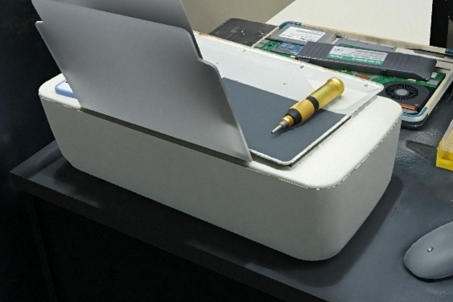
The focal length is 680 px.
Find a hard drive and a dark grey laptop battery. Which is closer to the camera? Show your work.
Hard drive: pixel (293, 31), depth: about 121.9 cm
Dark grey laptop battery: pixel (417, 66), depth: about 104.1 cm
Depths: 104.1 < 121.9
Closer: dark grey laptop battery
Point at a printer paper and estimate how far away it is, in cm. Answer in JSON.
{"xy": [157, 12], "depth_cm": 60.4}
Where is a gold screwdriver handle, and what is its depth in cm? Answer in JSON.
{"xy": [315, 103], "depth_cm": 77.3}
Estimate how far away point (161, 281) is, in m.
0.861
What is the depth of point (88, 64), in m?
0.740
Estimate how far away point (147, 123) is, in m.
0.765
